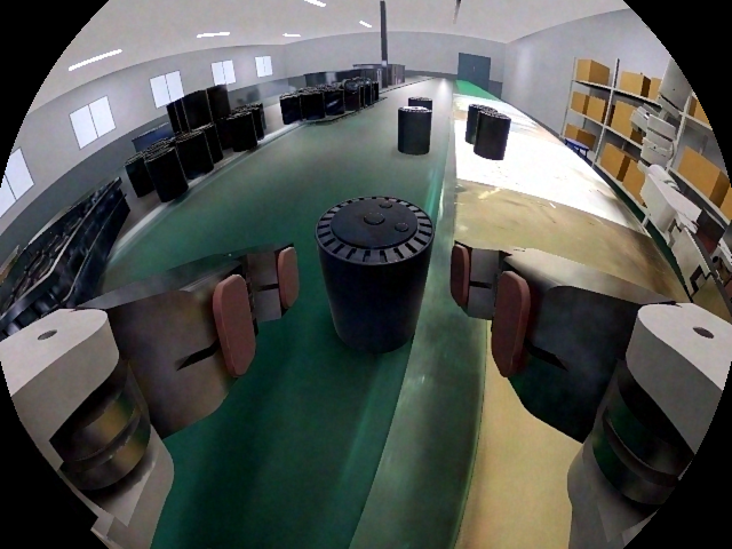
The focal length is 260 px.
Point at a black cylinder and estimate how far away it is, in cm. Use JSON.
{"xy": [364, 268], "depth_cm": 10.9}
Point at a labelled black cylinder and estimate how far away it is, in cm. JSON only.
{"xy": [418, 141], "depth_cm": 40.5}
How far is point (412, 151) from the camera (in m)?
0.42
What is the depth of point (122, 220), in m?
0.31
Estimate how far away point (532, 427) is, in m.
0.11
